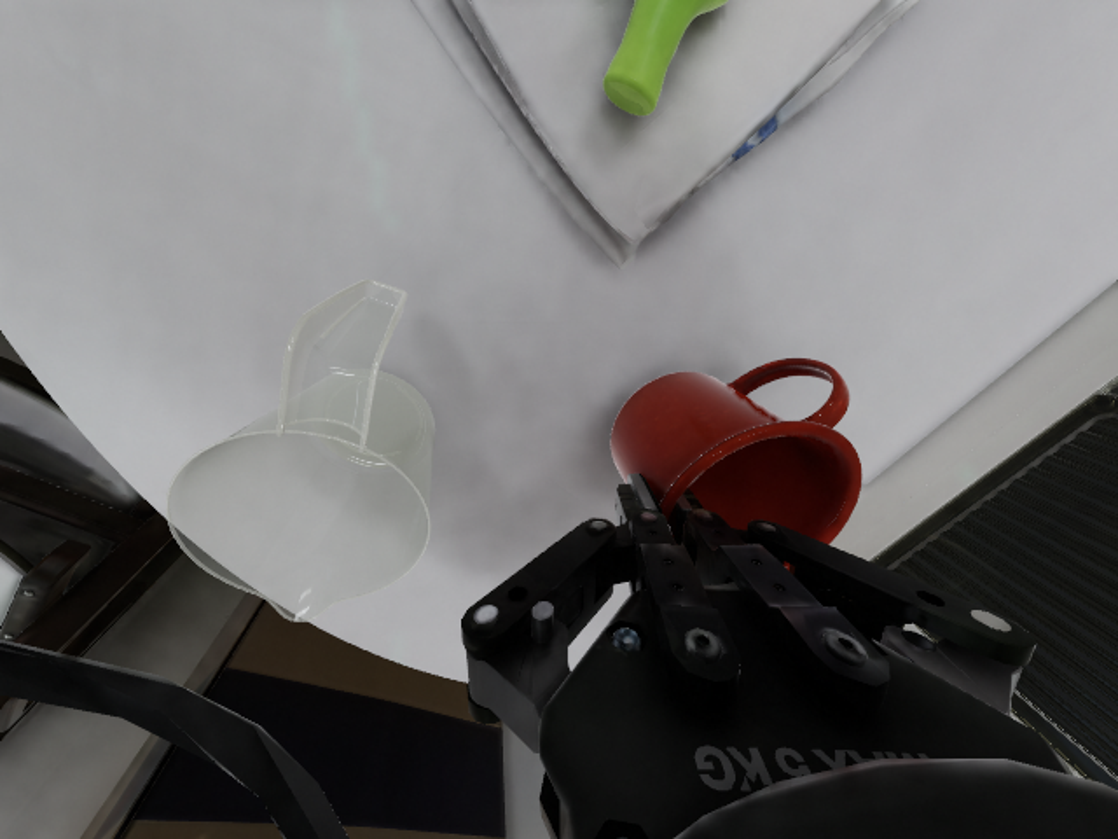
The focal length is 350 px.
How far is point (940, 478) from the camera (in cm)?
27.5
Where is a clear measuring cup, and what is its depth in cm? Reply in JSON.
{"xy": [283, 521], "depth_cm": 15.8}
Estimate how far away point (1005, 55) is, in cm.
17.1
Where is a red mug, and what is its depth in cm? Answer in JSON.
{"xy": [727, 462], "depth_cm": 21.3}
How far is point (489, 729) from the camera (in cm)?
74.0
